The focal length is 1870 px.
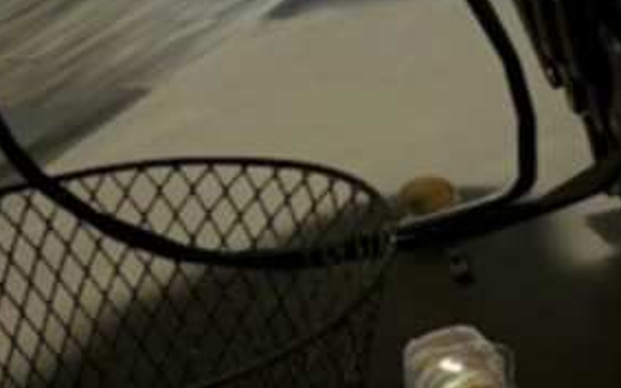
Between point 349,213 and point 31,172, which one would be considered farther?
point 349,213

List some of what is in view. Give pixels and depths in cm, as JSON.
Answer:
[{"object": "black wire mesh bowl", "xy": [376, 281], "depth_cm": 55.2}, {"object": "round tan disc", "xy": [428, 200], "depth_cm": 80.7}, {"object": "clear plastic package", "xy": [472, 382], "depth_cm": 64.6}]

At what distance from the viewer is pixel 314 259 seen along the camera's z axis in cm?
64.3

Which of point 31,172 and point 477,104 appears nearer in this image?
point 31,172

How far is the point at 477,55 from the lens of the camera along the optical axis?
1.043 metres

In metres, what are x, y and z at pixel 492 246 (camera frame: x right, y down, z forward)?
(0.078, 0.023, 0.809)

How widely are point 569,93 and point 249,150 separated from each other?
0.773ft

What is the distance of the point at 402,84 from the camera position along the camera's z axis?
3.334 feet

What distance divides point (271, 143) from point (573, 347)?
28.5 cm

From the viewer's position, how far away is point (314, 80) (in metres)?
1.042

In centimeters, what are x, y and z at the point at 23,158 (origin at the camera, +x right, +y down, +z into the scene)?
(-10.3, -1.3, 66.7)

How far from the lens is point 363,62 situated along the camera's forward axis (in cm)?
105.9

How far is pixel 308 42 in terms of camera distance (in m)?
1.106

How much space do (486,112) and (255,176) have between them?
0.126 metres

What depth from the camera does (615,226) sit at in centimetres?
81.2

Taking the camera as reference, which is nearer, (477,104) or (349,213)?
(349,213)

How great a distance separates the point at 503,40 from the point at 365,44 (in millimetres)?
502

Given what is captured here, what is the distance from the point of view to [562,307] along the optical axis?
0.747 m
